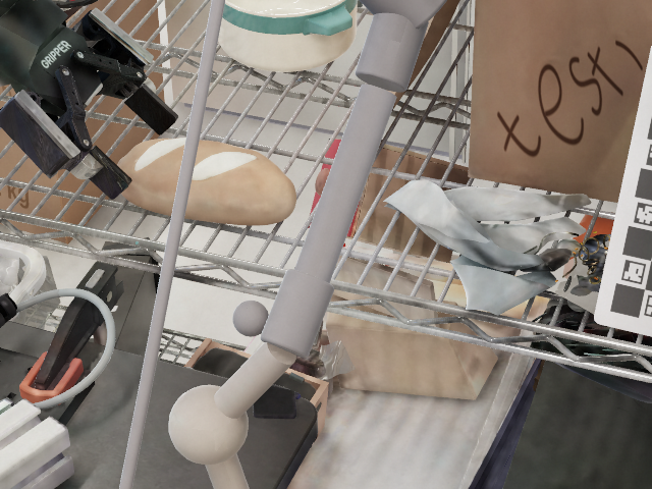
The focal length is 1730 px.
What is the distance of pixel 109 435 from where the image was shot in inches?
41.79

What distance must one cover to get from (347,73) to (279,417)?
0.457 m

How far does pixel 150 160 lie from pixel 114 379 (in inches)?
8.99

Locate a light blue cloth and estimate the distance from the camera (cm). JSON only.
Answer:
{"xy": [481, 261], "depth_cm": 123.3}

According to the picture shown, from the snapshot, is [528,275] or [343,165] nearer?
[343,165]

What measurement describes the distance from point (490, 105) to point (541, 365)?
50.8cm

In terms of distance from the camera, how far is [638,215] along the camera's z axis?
46.19 inches

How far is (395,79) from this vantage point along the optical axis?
833mm

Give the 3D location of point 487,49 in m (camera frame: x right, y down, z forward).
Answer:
(0.117, -0.141, 1.256)

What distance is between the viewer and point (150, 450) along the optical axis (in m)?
1.050

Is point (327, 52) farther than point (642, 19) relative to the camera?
Yes

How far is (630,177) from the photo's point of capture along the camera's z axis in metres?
1.174

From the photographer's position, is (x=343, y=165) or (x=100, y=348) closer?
(x=343, y=165)

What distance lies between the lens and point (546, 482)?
1.598 m

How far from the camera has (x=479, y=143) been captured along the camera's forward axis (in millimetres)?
1306

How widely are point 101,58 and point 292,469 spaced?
1.293 ft

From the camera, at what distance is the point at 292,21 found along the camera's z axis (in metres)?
1.413

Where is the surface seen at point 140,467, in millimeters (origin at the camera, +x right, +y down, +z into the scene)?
(-112, 134, 1040)
